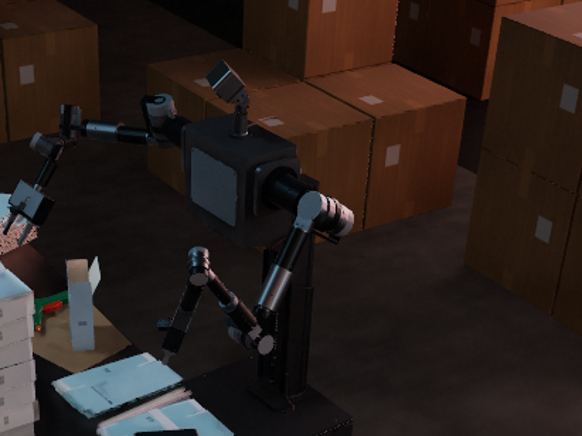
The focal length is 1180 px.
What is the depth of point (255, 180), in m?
3.31
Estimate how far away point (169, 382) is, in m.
3.38
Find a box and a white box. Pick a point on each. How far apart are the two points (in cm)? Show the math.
Box: at (80, 292), depth ≈ 342.2 cm
White box: at (10, 303), depth ≈ 288.6 cm
Offset in the image plane ≈ 12.2 cm
Depth offset = 342.2 − 288.6 = 53.6 cm
Distance = √(offset in the image plane² + depth offset²) = √(12.2² + 53.6²) = 55.0 cm
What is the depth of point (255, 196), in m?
3.34
